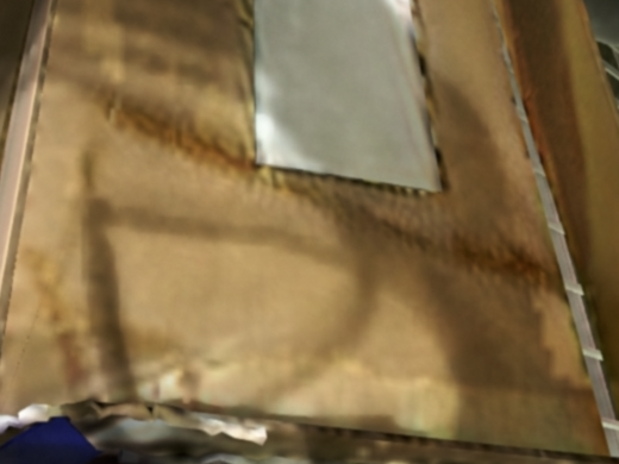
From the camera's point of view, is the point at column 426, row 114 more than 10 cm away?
yes
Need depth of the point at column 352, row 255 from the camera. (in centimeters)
20.1 cm
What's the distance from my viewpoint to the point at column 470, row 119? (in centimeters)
25.5 cm
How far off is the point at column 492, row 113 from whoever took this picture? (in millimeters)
262 mm
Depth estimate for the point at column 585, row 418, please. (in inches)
8.4 in
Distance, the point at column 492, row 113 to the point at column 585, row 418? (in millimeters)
104 mm
